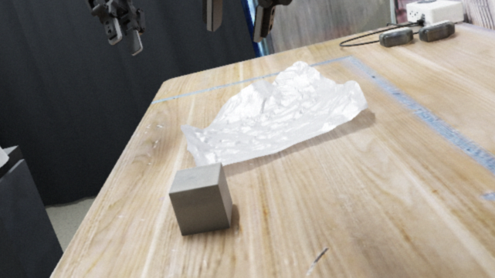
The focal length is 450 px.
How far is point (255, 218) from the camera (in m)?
0.473
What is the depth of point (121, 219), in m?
0.549
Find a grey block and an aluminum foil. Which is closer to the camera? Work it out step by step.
Grey block: at (201, 191), depth ≈ 45.7 cm
Aluminum foil: at (293, 101), depth ≈ 75.0 cm
Compare the depths: 45.7 < 75.0
Answer: grey block
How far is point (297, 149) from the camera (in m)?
0.608
